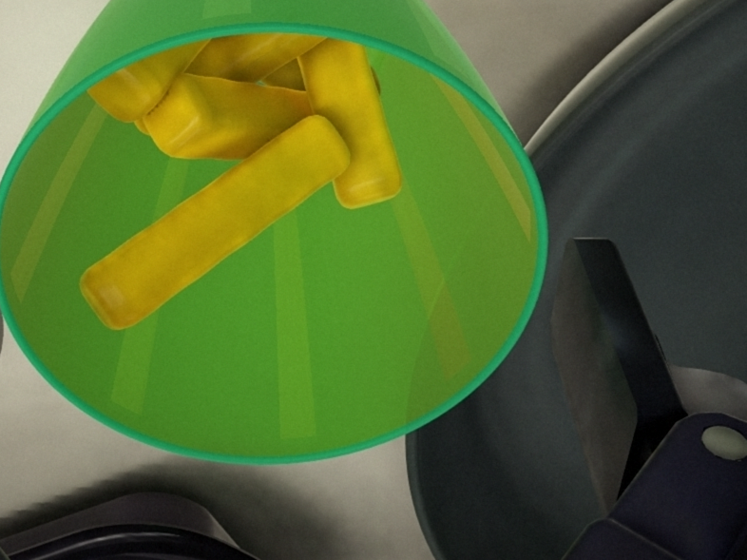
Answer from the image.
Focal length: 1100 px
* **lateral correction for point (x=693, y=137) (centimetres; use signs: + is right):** 9
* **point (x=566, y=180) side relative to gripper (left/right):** right
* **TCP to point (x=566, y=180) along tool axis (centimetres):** 5
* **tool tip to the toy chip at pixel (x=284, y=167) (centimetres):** 1
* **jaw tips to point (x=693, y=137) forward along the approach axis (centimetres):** 5
